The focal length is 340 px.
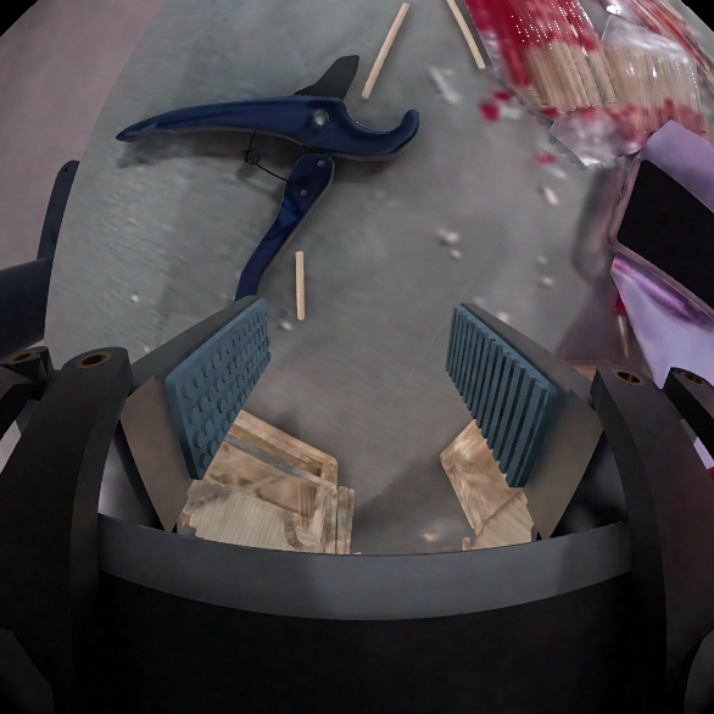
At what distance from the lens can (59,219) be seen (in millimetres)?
586

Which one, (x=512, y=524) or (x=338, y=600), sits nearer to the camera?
(x=338, y=600)

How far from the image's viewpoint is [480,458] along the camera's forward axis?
26.1 cm

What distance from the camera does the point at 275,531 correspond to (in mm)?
166

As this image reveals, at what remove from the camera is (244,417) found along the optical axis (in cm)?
24.0

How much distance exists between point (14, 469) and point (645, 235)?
307mm

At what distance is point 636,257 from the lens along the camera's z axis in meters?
0.18

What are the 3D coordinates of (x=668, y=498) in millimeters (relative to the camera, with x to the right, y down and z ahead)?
(24, 11, 16)

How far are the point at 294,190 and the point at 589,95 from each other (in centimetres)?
21.4

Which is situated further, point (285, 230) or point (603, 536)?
point (285, 230)

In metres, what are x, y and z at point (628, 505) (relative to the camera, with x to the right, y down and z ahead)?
(0.024, 0.013, 0.021)

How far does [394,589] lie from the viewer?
0.02m

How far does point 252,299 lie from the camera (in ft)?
0.32

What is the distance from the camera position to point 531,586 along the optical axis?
0.056 feet

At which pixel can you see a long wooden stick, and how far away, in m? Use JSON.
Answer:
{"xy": [477, 54], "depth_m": 0.146}

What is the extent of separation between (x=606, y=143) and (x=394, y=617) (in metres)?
0.28

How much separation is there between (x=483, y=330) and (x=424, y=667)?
0.246 feet

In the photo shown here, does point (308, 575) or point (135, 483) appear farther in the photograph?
point (135, 483)
